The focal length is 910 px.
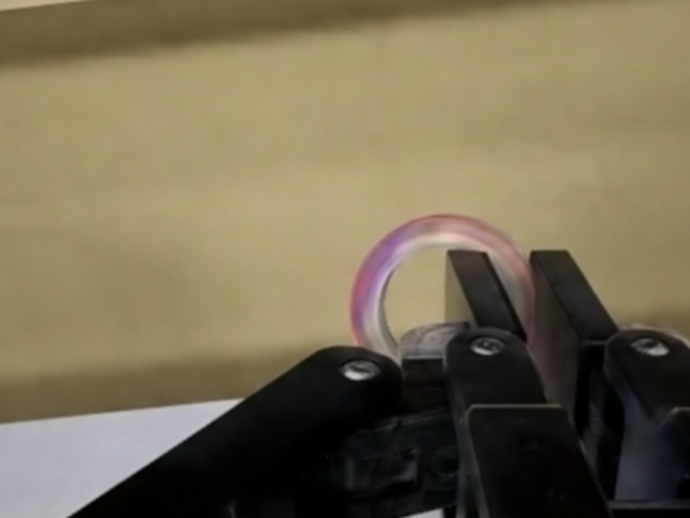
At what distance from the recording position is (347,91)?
36.7cm

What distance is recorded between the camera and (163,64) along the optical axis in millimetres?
360

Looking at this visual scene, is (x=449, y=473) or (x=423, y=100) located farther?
(x=423, y=100)

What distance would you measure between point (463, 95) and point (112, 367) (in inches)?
7.95

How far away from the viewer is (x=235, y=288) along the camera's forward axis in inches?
15.98

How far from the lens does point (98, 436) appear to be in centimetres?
28.6

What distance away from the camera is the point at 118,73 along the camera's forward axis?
0.361 metres

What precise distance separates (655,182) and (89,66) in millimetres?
238

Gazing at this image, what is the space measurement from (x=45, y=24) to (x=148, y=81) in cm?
4.4

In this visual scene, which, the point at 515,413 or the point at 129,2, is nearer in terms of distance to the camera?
the point at 515,413

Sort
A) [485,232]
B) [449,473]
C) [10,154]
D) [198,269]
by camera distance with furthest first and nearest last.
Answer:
[198,269] > [10,154] > [485,232] > [449,473]

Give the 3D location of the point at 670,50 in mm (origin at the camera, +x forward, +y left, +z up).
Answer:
(363, -129, 83)

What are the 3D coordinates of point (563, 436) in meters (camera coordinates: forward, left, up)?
(0.098, -0.023, -0.019)

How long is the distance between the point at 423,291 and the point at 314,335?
5.4 cm

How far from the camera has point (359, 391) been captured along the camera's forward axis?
11.6 centimetres

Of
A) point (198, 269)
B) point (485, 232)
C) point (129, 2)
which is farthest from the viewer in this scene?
point (198, 269)

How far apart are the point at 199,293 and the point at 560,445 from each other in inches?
12.67

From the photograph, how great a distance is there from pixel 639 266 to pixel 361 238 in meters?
0.125

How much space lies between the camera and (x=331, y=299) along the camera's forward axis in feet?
1.344

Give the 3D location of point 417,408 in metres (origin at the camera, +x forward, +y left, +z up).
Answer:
(0.122, -0.010, -0.020)

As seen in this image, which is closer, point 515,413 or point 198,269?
point 515,413

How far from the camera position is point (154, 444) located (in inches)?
11.01

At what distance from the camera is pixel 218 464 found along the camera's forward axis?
0.331 ft
